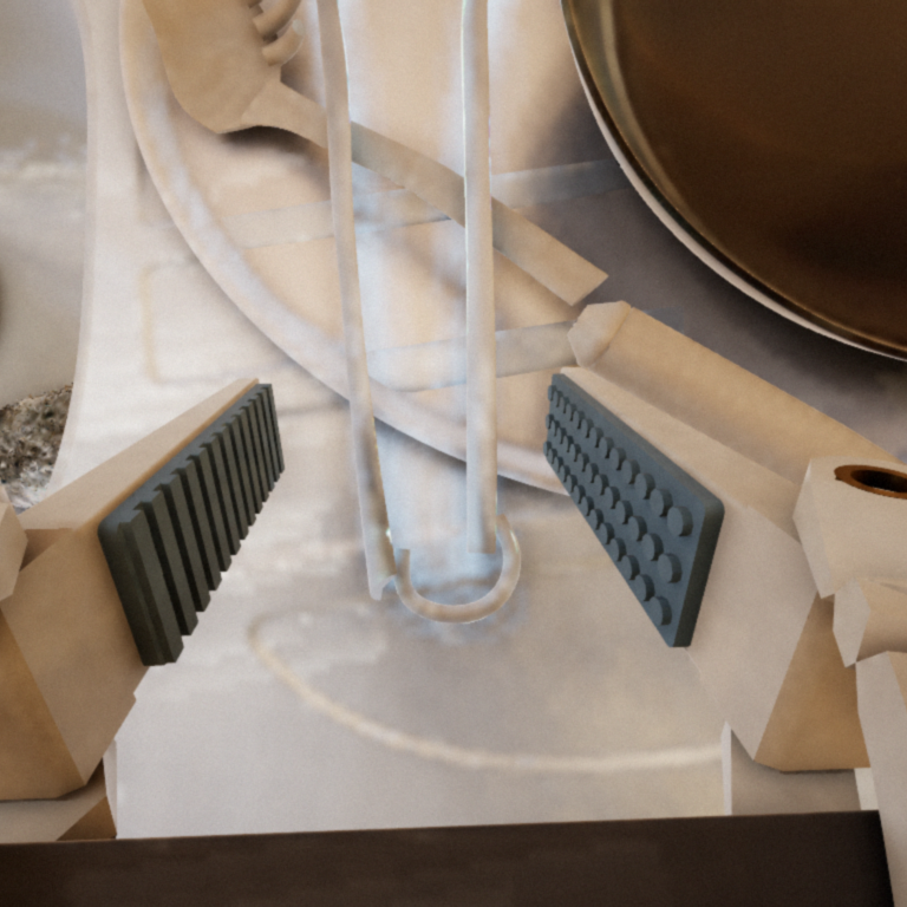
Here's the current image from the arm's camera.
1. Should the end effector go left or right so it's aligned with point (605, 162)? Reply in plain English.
Going by the photo, right.
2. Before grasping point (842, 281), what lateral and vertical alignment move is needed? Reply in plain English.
About 12.0 cm to the right and 2.5 cm up.
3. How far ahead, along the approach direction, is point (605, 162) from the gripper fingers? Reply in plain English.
Point (605, 162) is 7.5 cm ahead.
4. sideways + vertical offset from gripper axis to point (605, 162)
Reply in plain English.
The in-plane displacement from the gripper axis to point (605, 162) amounts to 6.2 cm to the right and 5.8 cm up.
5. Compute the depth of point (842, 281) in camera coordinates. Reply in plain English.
About 13.2 cm.
